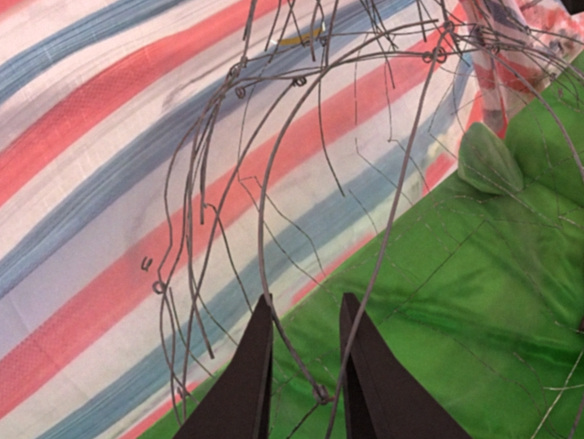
Operator: Estimate the distance between the camera and point 398,226.
Robot: 50.0 cm
Operator: Calculate the distance from point 405,382 to point 477,272.
Robot: 39.0 cm
Operator: From the camera, how far is point 426,347?
Robot: 37.9 cm
Operator: Which is closer: point 404,362, point 405,382?
Robot: point 405,382
Operator: Estimate the true distance between point 426,347 and point 492,138.
Robot: 27.7 cm
Operator: From the camera's point of view, which is nearer: point 200,419 or point 477,272?
Robot: point 200,419
Operator: From where this photo was taken, how far away is point 492,138?
Robot: 46.3 cm
Operator: Estimate the real-world distance between point 200,419 and point 398,226.
Robot: 45.9 cm
